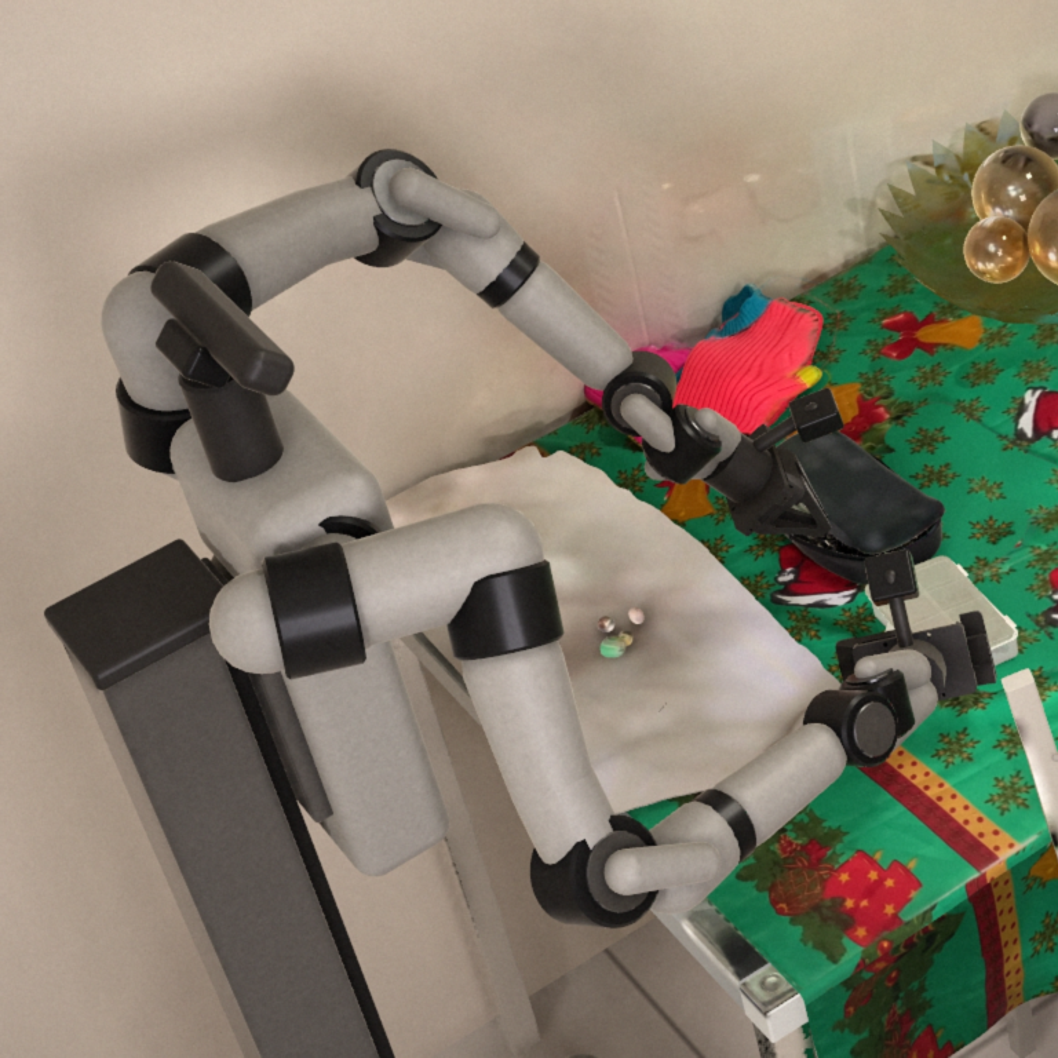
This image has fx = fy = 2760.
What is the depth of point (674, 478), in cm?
247.5
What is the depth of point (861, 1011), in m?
2.385
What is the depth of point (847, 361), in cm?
298.3
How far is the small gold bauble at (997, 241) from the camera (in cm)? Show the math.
Real size ≈ 7.2 cm
Endpoints: (997, 216), (997, 283)
Apparent size = 283 - 216 = 67 px
Depth = focal length × real size / apparent size = 2760 × 7.2 / 67 = 296.6 cm
